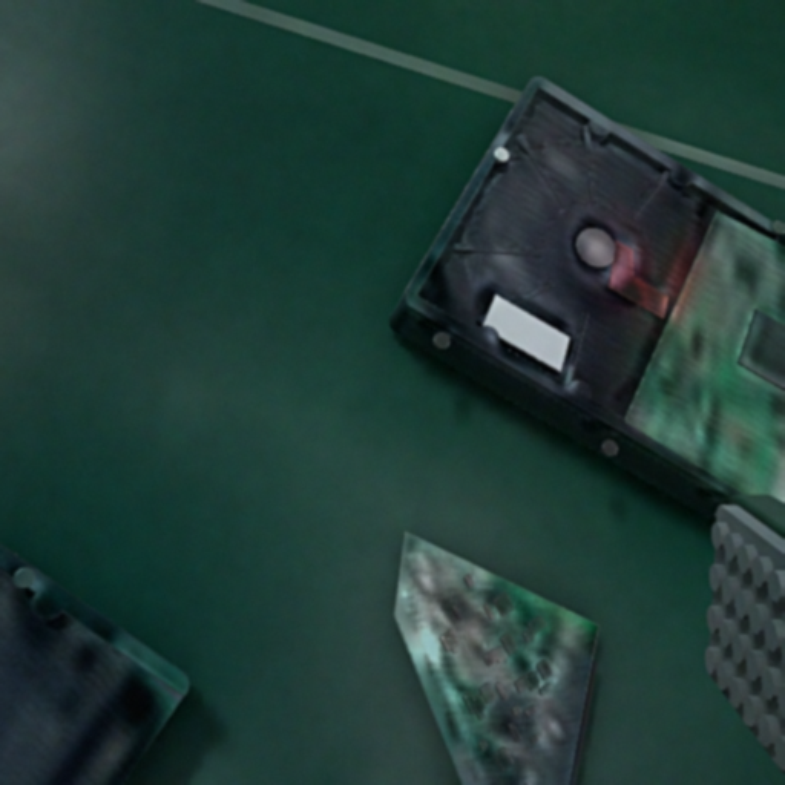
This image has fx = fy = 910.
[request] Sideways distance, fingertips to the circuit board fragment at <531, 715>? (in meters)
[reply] It's 0.045 m to the right.
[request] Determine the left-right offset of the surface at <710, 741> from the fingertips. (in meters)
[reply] Just about 0.104 m to the right.
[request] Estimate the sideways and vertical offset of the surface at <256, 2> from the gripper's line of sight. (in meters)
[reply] You'd go 0.043 m to the left and 0.128 m up.
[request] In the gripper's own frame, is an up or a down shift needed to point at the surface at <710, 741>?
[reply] In the gripper's frame, the vertical direction toward the surface at <710, 741> is down.
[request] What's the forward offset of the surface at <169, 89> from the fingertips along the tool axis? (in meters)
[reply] Approx. 0.197 m.
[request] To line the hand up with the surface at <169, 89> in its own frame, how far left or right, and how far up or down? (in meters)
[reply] The sideways and vertical offset from the gripper's axis to the surface at <169, 89> is 0.069 m to the left and 0.095 m up.
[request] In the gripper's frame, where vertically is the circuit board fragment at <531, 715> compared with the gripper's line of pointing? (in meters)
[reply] You need 0.092 m down.
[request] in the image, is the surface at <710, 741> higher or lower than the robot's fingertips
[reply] In the image, the surface at <710, 741> appears lower than the robot's fingertips.
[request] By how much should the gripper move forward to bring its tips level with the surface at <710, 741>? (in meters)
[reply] I'd say 0.145 m.
